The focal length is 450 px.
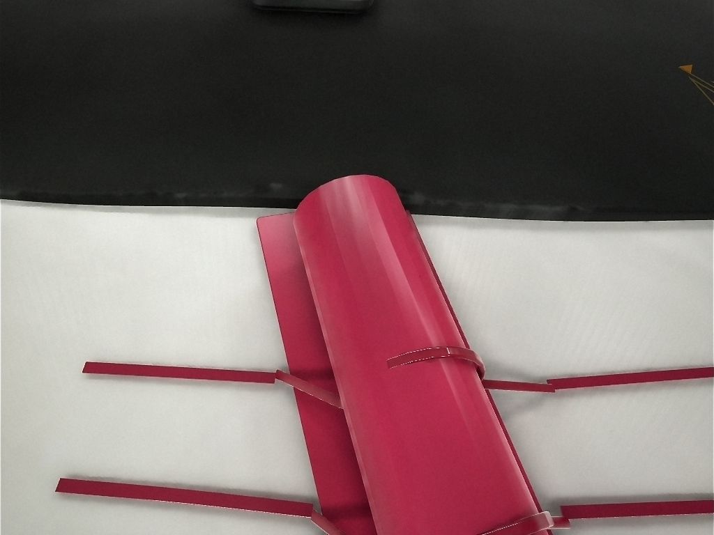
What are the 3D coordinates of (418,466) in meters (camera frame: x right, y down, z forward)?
(0.009, 0.031, 0.069)

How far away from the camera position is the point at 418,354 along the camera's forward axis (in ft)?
0.252

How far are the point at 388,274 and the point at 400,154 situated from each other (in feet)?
0.212

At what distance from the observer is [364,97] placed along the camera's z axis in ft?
0.498

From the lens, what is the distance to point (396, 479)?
2.76 inches

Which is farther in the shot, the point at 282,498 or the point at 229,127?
the point at 229,127

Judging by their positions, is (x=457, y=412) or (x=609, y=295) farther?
(x=609, y=295)

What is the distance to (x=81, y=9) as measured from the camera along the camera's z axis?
170 millimetres

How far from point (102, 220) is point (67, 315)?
2.9 cm

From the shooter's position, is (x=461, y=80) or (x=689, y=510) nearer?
(x=689, y=510)

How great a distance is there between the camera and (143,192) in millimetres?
125

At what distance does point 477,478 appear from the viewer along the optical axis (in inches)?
2.66

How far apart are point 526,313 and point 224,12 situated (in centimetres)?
15.6

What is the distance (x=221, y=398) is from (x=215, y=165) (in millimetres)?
68

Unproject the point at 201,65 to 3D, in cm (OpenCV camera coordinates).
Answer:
(-5.4, -7.0, 15.5)

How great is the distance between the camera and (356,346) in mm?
81

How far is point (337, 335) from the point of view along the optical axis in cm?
8.5
